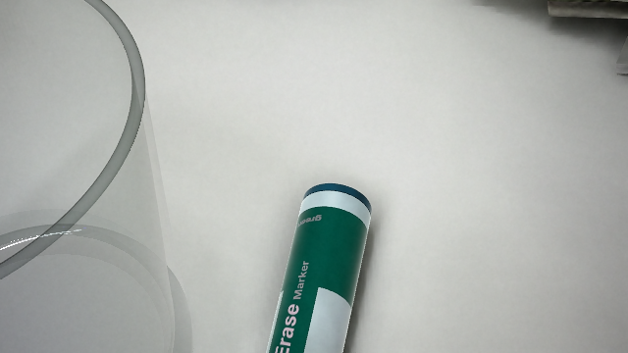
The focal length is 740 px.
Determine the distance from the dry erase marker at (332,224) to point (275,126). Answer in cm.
5.9
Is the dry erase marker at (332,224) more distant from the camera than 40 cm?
no
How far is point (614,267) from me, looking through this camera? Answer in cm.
20.6
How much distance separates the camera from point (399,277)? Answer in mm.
203
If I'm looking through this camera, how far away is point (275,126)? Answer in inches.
9.4
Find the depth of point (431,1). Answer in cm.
28.0
